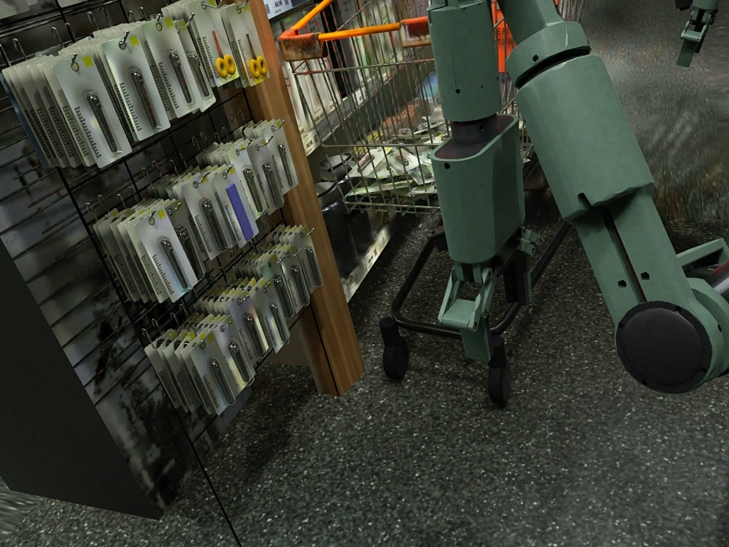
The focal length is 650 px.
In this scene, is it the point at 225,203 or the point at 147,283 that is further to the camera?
the point at 225,203

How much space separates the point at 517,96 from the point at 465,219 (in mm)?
106

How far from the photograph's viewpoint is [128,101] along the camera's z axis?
2.661 ft

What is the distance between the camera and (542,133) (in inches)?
16.91

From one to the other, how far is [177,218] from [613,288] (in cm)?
64.6

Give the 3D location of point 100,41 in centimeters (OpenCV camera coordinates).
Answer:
(-32.5, -28.6, 80.5)

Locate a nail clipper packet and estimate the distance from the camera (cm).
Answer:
(212, 359), 94.6 cm

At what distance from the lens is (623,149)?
410mm

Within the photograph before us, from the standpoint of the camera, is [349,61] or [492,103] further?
[349,61]

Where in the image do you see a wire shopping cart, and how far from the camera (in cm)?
(296, 44), 109.3 cm

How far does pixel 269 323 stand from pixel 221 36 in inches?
17.90

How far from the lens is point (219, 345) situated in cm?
98.8

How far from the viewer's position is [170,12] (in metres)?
0.953

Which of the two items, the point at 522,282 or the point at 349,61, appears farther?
the point at 349,61

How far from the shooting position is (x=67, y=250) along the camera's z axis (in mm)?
965

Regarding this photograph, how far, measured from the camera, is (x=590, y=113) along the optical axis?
1.350 feet

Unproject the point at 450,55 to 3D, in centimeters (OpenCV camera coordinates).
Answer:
(6.3, -15.8, 47.1)

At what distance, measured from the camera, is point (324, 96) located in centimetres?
161.2

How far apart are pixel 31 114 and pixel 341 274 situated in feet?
3.058

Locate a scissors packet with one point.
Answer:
(209, 15)
